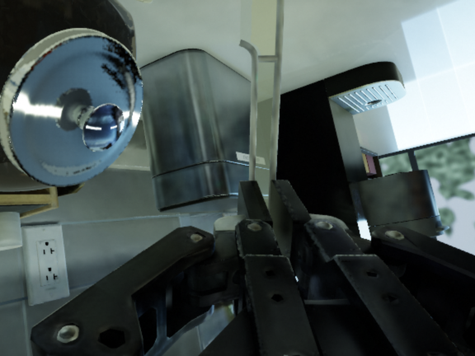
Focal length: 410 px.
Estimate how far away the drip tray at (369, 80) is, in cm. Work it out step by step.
True span ≈ 13.9 cm
Edges: (330, 99), (401, 76)
Span in pixels = √((401 - 330)² + (99 - 76)²) = 75 px
Distance = focal length × true span / span in pixels = 410 × 13.9 / 75 = 76.0 cm
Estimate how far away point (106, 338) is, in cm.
8.6
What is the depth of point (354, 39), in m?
0.642
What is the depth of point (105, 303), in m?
0.093
